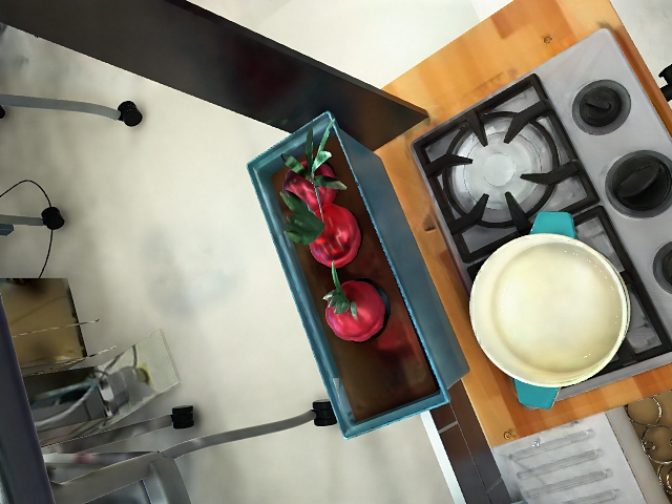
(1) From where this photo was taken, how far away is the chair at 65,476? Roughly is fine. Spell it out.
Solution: one hundred twelve centimetres
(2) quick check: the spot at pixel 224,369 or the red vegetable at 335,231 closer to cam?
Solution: the red vegetable at 335,231
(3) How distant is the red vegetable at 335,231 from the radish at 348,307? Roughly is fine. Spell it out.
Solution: seven centimetres
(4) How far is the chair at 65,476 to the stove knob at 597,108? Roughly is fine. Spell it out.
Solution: one hundred five centimetres
